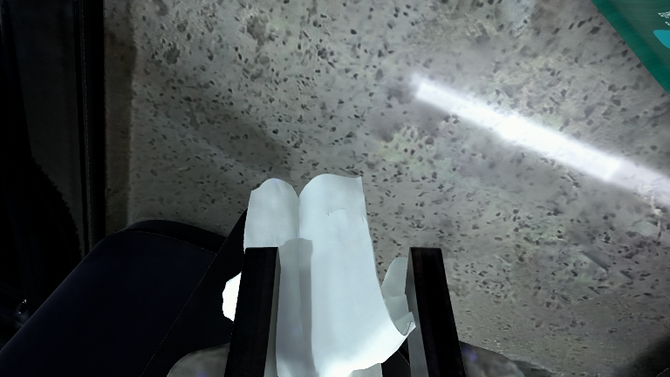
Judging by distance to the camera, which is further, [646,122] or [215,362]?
[646,122]

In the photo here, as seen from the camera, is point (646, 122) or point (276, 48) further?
point (276, 48)

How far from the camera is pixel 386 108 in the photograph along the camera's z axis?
27.8cm

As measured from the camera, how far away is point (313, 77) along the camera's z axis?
28.0cm

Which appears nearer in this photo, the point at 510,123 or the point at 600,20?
the point at 600,20

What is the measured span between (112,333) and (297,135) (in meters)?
0.149

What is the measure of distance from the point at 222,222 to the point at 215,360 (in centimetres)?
26.9

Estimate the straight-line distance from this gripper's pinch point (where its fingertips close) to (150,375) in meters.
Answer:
0.145

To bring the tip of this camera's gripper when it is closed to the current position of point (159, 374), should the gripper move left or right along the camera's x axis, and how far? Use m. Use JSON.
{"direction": "left", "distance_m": 0.078}

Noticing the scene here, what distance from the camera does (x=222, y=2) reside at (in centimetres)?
27.1

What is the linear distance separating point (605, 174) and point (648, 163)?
0.060ft

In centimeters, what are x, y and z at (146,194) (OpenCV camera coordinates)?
(-13.1, 0.4, 37.6)

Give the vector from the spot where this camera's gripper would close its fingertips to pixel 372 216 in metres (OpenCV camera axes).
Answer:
(0.021, -0.004, 0.191)

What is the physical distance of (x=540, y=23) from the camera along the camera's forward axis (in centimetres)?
23.0

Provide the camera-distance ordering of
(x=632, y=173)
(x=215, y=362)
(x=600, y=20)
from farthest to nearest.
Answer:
(x=632, y=173), (x=600, y=20), (x=215, y=362)

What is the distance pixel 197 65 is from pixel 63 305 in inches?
6.31

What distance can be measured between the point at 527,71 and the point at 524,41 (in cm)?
1.4

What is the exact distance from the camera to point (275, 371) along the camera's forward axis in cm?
11.7

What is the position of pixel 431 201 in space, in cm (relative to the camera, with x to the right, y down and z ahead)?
(5.4, 0.7, 30.3)

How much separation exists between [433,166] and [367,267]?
18.9 cm

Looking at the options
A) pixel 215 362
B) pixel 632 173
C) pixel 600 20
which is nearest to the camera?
pixel 215 362

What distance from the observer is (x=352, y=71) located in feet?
0.890

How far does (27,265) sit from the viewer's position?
1.183 ft

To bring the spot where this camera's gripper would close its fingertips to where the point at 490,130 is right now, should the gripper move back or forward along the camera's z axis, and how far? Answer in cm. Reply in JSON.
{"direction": "forward", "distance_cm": 13.5}

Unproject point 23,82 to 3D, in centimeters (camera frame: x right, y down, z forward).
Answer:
(-15.4, -5.2, 26.9)

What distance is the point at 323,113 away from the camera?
29.2 cm

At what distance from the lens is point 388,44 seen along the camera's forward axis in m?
0.257
